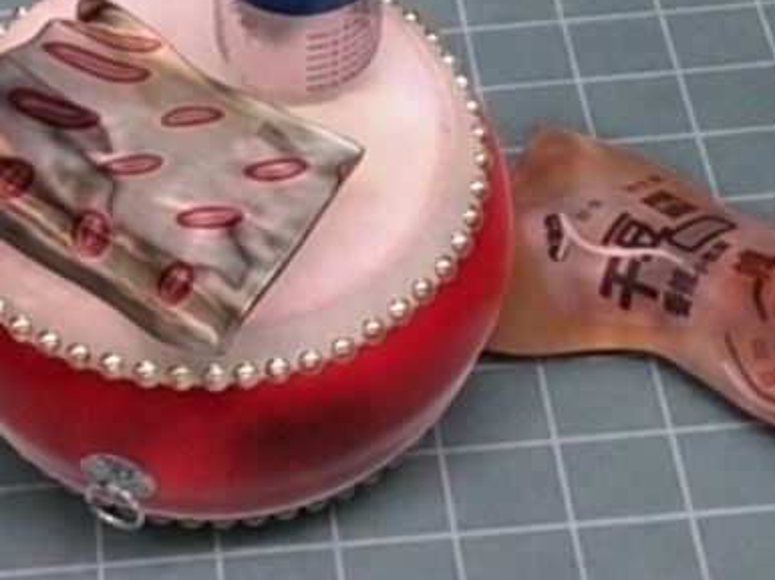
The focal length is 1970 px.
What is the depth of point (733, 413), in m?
0.821
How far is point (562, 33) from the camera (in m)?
0.960
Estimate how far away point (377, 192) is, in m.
0.740
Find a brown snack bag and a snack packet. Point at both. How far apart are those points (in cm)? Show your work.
Brown snack bag: at (651, 240), depth ≈ 84.0 cm
Snack packet: at (232, 178), depth ≈ 70.3 cm
Gap in the image plane ≈ 18.6 cm
Depth gap = 84.0 − 70.3 = 13.7 cm
Distance = √(gap in the image plane² + depth gap²) = √(18.6² + 13.7²) = 23.1 cm
